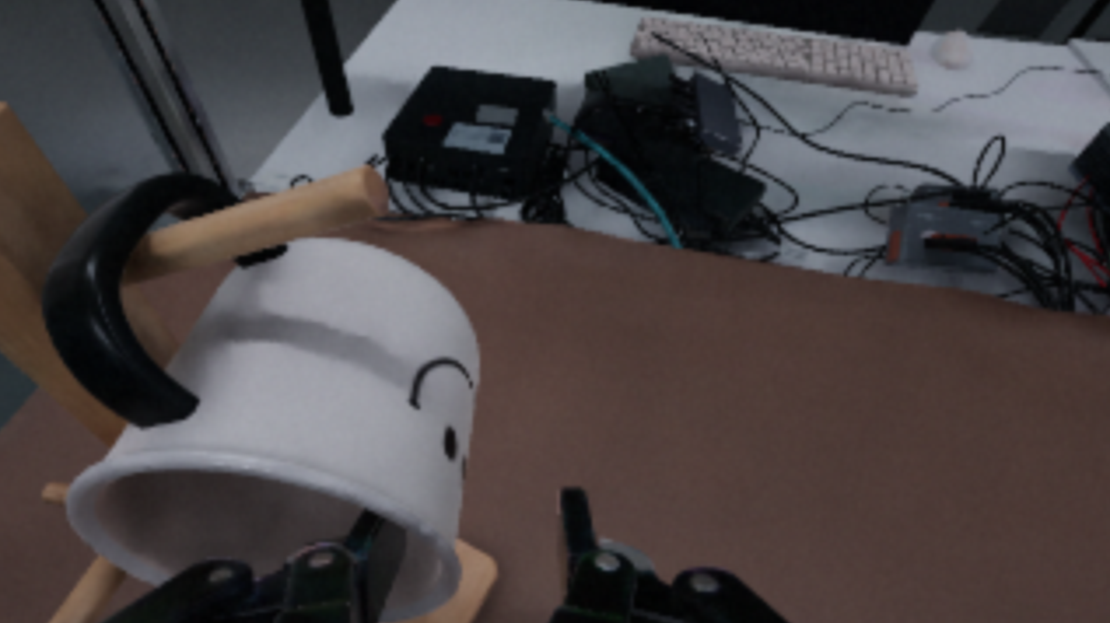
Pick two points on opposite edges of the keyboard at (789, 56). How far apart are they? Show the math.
Real span: about 42.5 cm
Opposite edges: (634, 35), (913, 74)
Apparent span = sqrt((913 - 634)^2 + (74 - 35)^2) = 282 px
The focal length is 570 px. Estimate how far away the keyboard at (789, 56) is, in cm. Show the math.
Depth = focal length * real span / apparent span = 570 * 42.5 / 282 = 85.9 cm
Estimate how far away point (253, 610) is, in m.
0.11
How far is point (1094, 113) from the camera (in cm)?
83.2
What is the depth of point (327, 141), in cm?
75.8
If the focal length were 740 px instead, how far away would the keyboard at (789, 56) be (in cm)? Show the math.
Depth = focal length * real span / apparent span = 740 * 42.5 / 282 = 111.5 cm
